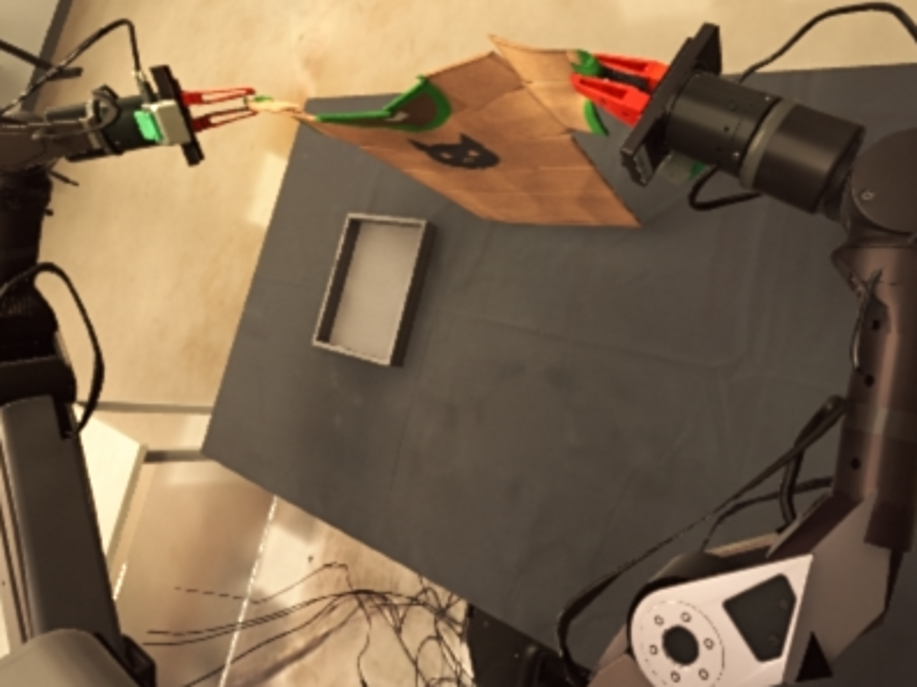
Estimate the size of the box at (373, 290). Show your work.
Actual span ≈ 28.6 cm
Endpoints: (356, 357), (392, 218)
Span in pixels = √((392 - 356)² + (357 - 218)²) = 144 px
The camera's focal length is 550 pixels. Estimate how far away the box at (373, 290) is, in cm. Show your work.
Distance from the camera = focal length × actual span / span in pixels = 550 × 28.6 / 144 = 109.2 cm
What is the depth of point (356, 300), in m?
1.122
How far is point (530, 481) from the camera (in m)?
0.857
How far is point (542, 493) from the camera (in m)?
0.844
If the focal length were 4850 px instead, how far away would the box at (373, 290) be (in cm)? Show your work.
Distance from the camera = focal length × actual span / span in pixels = 4850 × 28.6 / 144 = 963.3 cm
